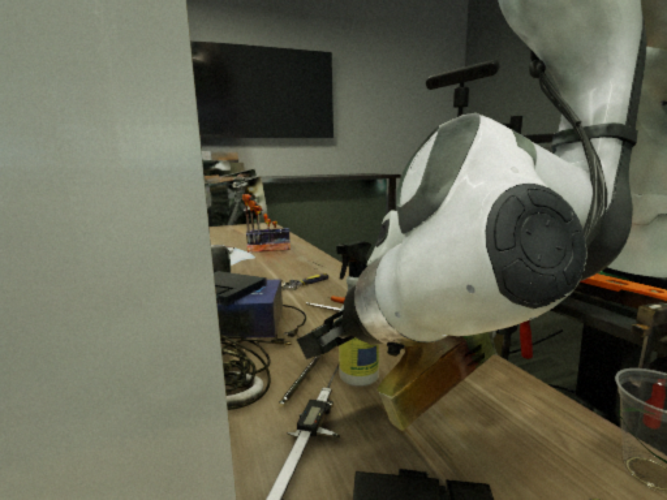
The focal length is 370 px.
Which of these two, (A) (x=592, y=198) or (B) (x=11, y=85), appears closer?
(B) (x=11, y=85)

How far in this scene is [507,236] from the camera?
7.84 inches

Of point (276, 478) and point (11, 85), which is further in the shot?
point (276, 478)

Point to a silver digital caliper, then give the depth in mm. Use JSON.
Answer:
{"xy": [305, 426], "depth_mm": 514}

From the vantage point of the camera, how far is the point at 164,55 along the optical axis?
0.185 m

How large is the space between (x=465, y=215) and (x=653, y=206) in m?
0.614

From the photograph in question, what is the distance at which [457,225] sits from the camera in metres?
0.220

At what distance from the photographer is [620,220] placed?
0.279 metres

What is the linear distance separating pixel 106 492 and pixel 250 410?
0.367 meters

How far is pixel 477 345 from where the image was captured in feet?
1.224

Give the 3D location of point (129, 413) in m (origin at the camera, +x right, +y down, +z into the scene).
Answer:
(-0.119, 0.095, 0.215)

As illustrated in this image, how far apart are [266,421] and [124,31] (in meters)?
0.515

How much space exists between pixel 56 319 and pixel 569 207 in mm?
291

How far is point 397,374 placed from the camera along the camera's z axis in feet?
1.113

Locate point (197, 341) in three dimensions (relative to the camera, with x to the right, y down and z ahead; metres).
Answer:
(-0.081, 0.055, 0.221)

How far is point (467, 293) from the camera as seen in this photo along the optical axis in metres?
0.214

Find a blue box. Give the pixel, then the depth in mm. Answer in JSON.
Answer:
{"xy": [259, 324], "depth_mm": 805}

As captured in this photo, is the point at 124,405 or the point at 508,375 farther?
the point at 508,375

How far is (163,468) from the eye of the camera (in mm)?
229
